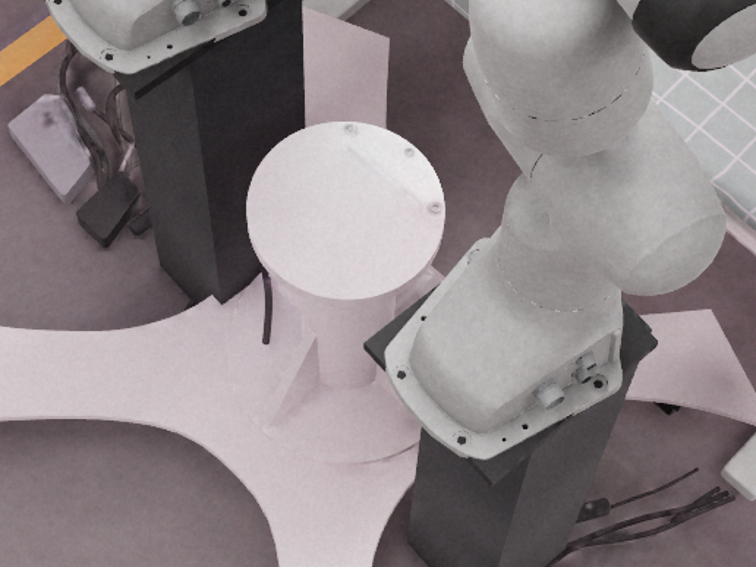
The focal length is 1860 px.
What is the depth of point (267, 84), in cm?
196.2
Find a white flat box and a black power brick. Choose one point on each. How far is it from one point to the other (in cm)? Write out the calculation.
White flat box: at (41, 125), depth ≈ 251.3 cm
Black power brick: at (106, 207), depth ≈ 246.9 cm
Difference across the image ≈ 14.8 cm
Depth difference = 251.3 - 246.9 = 4.4 cm
Straight-line distance = √(difference across the image² + depth difference²) = √(14.8² + 4.4²) = 15.4 cm
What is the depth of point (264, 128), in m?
2.037
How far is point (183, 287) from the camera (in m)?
2.441
